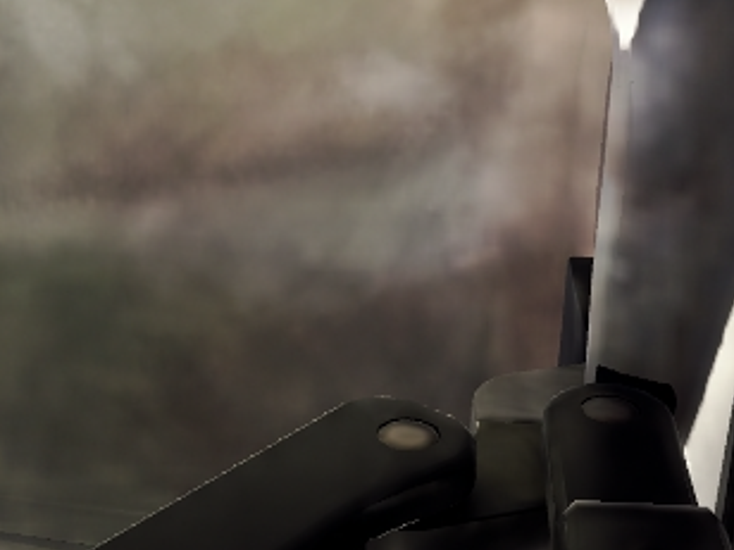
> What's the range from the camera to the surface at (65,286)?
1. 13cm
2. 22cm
2.
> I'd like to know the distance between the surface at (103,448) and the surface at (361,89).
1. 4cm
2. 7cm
2.
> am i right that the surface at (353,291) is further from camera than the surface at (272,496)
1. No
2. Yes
2.
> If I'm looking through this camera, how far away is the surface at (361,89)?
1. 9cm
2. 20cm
2.
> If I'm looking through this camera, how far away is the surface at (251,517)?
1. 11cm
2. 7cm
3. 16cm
1.
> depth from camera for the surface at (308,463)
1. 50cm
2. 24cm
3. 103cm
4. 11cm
4.
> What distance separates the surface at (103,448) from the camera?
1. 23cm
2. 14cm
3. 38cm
1.
